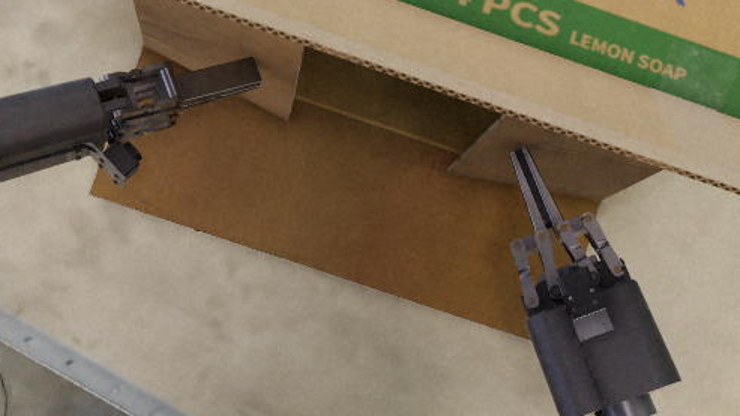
Please report the distance between the lens and pixel (138, 206).
(1) 540mm (2) 188mm (3) 318mm (4) 915mm
(4)
Is pixel (653, 370) nearer to the camera than pixel (185, 197), or the other way round?
(1) pixel (653, 370) (2) pixel (185, 197)
(1)
How far are pixel (571, 174) and pixel (138, 206) from each other?
(1) 372mm (2) 1337mm (3) 706mm
(1)
What distance separates pixel (730, 47) from the camera?
(1) 993mm (2) 695mm (3) 486mm (4) 1419mm
(2)
